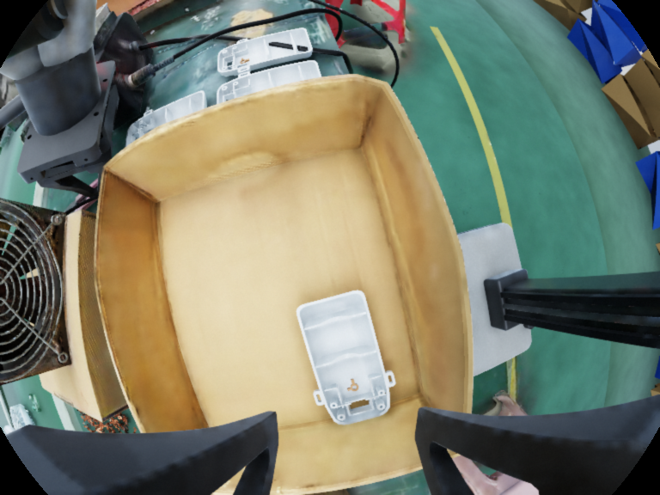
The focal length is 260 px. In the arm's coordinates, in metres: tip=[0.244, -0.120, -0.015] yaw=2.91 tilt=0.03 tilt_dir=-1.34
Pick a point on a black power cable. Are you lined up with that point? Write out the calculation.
Black power cable: pixel (159, 42)
Where the gripper would land: (341, 359)
Offset right in the image ≈ -0.197 m
Offset up in the image ≈ 0.303 m
Image right, in the arm's axes = (cos(yaw), sin(yaw)) = (cos(2.91), sin(2.91)) = (-0.973, 0.230)
Image up, in the arm's axes = (-sin(yaw), cos(yaw)) = (-0.230, -0.973)
Move = offset right × image right + offset up × image up = -0.197 × (-0.973, 0.230) + 0.303 × (-0.230, -0.973) = (0.122, -0.340) m
Target = tip + move = (0.244, -0.120) + (0.122, -0.340) = (0.366, -0.460) m
Distance to move = √(0.122² + (-0.340)²) = 0.361 m
Lined up (within 0.02 m)? 0.361 ≥ 0.02, so no
